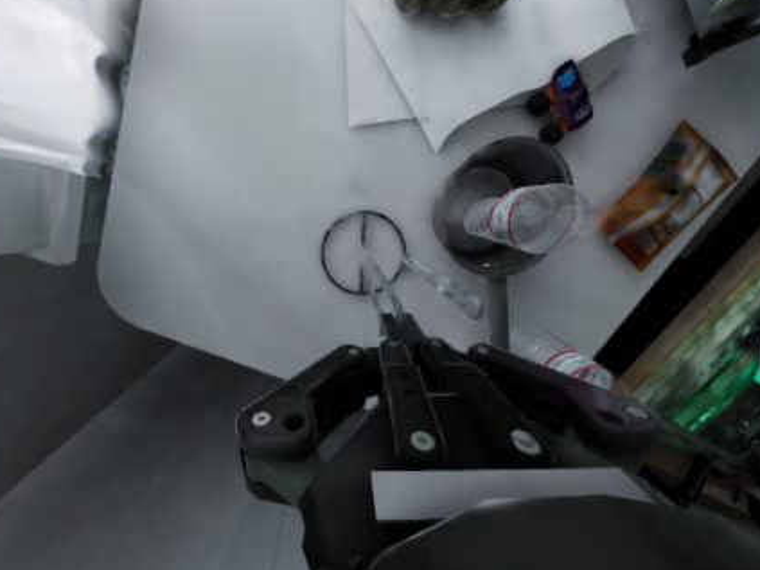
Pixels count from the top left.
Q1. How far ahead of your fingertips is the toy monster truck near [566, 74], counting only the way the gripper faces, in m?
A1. 0.221 meters

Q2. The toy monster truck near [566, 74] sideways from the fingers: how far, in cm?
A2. 22.3 centimeters to the right

